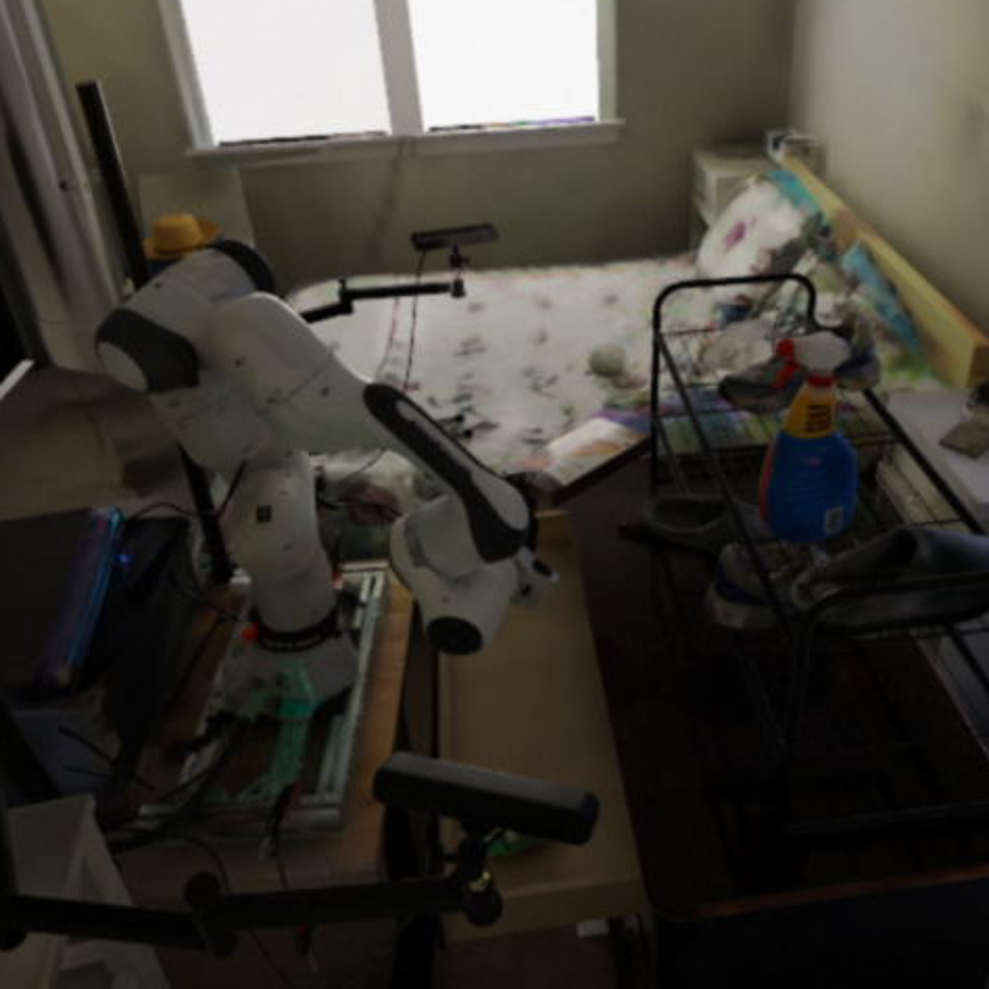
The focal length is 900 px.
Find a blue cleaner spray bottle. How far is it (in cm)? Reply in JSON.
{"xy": [791, 493], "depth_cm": 108.6}
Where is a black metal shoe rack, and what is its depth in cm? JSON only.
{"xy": [881, 589], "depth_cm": 91.3}
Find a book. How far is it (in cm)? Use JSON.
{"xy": [570, 464], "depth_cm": 136.9}
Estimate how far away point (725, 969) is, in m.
1.17
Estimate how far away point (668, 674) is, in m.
1.35
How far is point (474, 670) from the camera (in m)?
1.53
